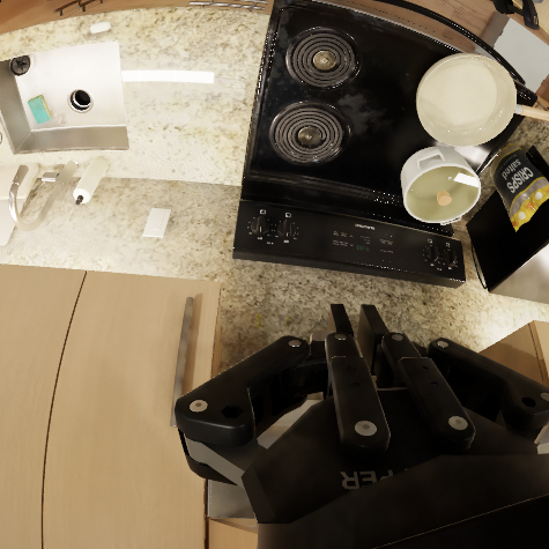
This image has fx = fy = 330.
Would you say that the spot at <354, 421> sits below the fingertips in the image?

yes

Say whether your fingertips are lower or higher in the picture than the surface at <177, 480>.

higher

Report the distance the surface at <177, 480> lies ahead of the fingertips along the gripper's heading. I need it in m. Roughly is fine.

0.12

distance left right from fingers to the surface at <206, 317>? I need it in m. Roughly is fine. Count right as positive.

-0.18

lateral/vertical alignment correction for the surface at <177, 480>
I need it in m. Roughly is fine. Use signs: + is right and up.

-0.20, -0.30

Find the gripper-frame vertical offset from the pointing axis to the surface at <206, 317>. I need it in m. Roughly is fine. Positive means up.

-0.14

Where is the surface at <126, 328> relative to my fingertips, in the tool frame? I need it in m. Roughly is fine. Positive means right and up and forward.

-0.30, -0.14, 0.27

